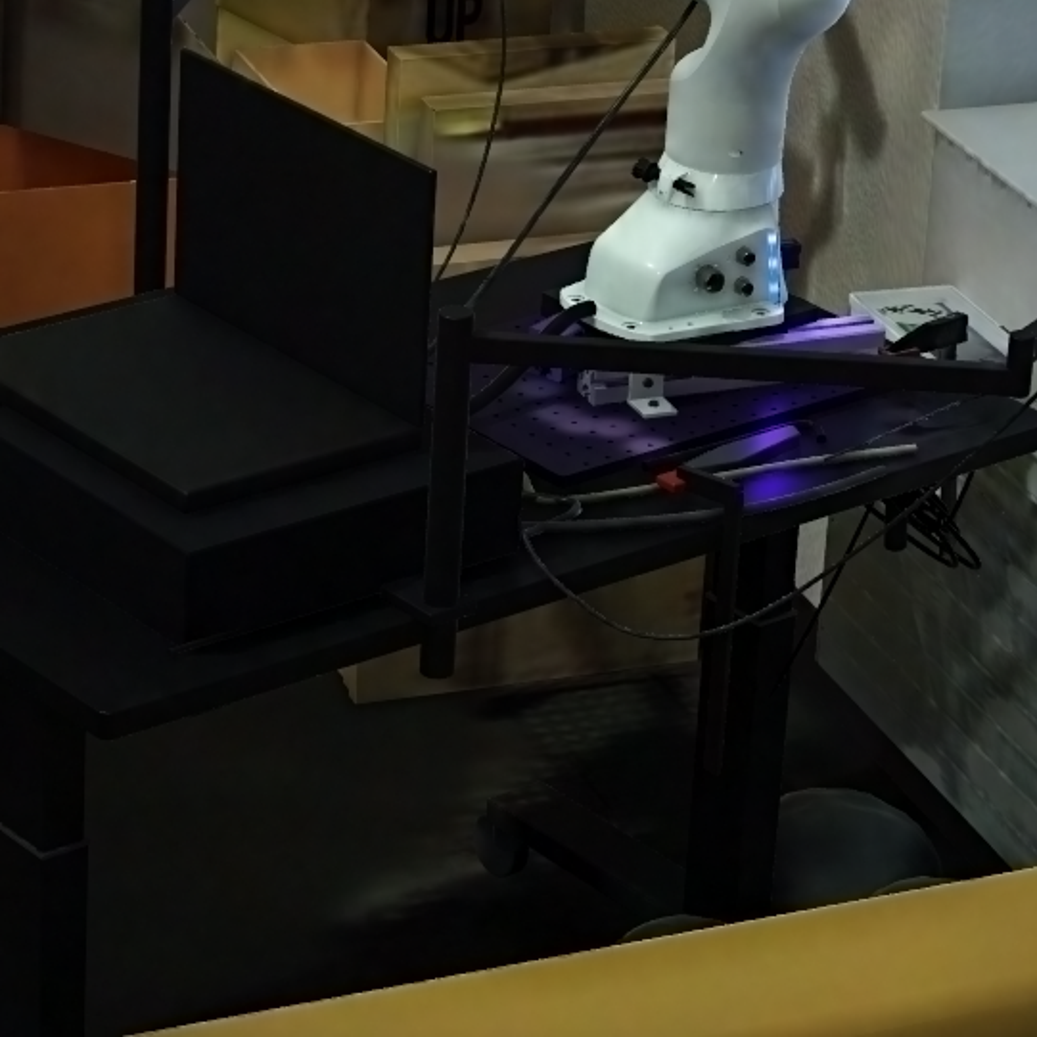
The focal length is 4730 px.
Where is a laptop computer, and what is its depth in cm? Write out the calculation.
Position in the image: (321, 206)
Opposite edges: (150, 492), (366, 136)
Apparent span = sqrt((366 - 150)^2 + (492 - 136)^2) = 416 px
Actual span ≈ 36.0 cm
Distance = focal length * actual span / apparent span = 4730 * 36.0 / 416 = 409.3 cm
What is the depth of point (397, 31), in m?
5.86
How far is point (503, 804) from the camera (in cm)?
500.2
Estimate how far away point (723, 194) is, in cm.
436.9
